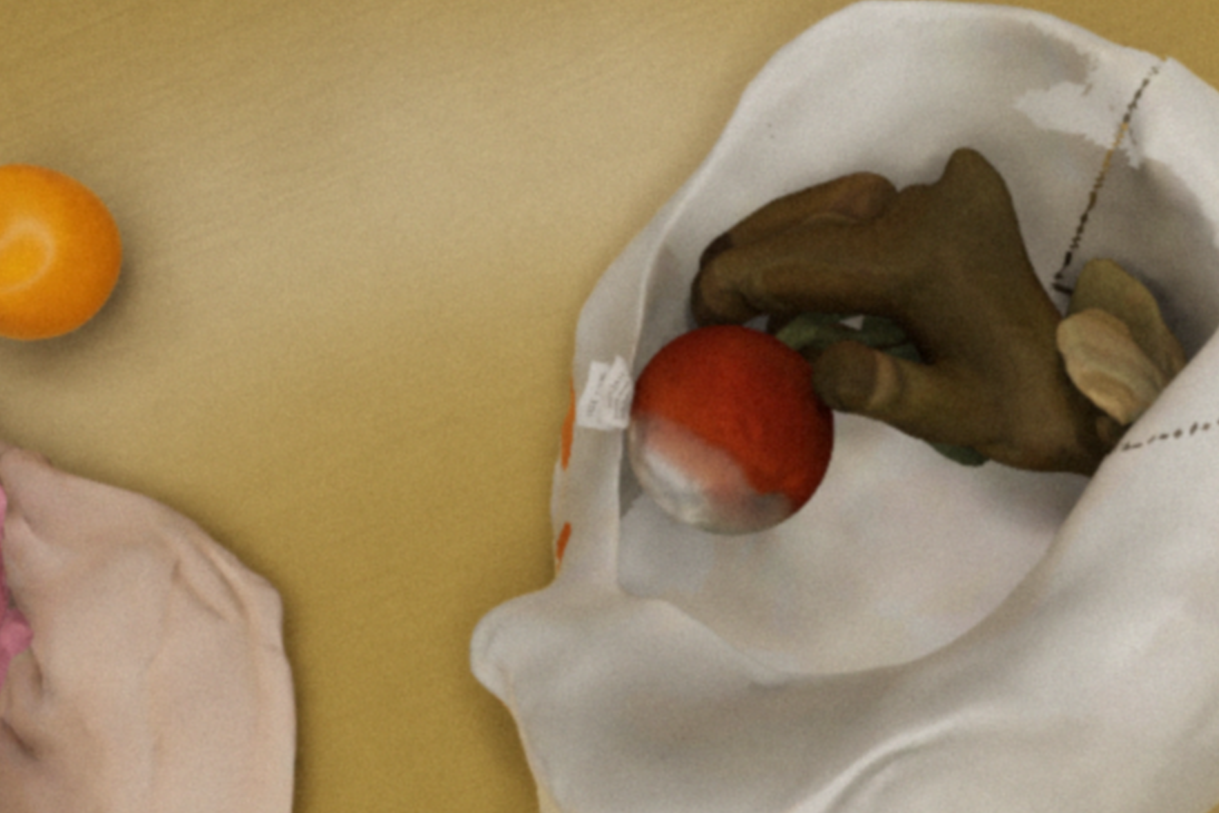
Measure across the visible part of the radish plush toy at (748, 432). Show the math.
True span ~ 7.7 cm
Edges: (734, 325), (762, 529)
Apparent span = sqrt((762 - 734)**2 + (529 - 325)**2) = 206 px
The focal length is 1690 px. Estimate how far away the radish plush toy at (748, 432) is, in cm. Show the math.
Depth = focal length * true span / apparent span = 1690 * 7.7 / 206 = 63.2 cm
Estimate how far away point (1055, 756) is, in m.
0.532
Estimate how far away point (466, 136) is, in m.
0.744
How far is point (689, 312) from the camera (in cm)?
67.7
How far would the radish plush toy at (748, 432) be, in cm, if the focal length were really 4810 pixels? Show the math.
Depth = focal length * true span / apparent span = 4810 * 7.7 / 206 = 179.8 cm
